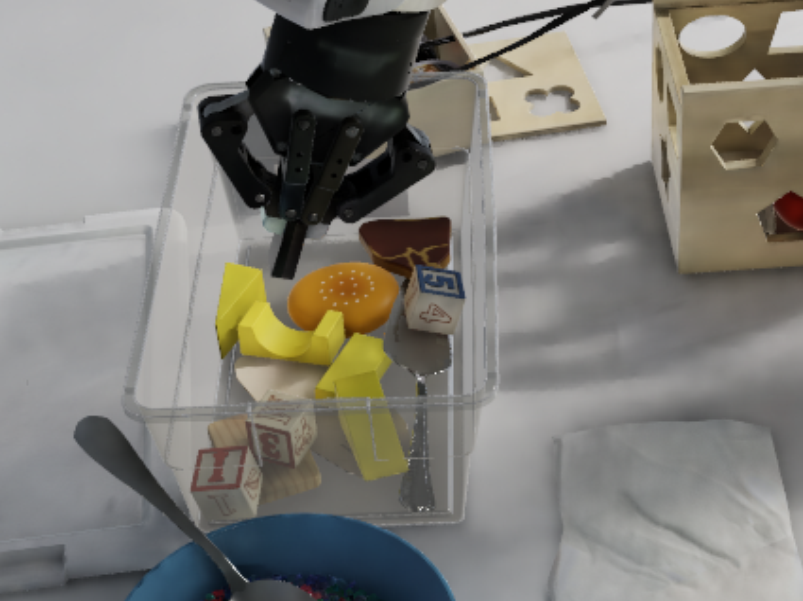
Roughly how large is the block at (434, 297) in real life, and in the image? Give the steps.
Real span: about 4.1 cm
Edge pixels: (429, 332), (440, 268)
Span in pixels = sqrt((440 - 429)^2 + (332 - 268)^2) = 65 px
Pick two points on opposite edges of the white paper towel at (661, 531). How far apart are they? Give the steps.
Real span: about 12.7 cm
Edge pixels: (563, 531), (791, 531)
Span in pixels = 791 - 563 = 228 px
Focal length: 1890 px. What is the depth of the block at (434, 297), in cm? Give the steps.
Distance = focal length * real span / span in pixels = 1890 * 4.1 / 65 = 119.2 cm
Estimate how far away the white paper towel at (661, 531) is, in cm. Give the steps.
Distance = focal length * real span / span in pixels = 1890 * 12.7 / 228 = 105.3 cm
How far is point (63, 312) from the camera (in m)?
1.231
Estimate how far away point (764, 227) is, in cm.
124.4
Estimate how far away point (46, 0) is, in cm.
158.7
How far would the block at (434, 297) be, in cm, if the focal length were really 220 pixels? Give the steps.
Distance = focal length * real span / span in pixels = 220 * 4.1 / 65 = 13.9 cm
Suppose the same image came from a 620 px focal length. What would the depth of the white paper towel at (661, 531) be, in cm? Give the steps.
Distance = focal length * real span / span in pixels = 620 * 12.7 / 228 = 34.5 cm
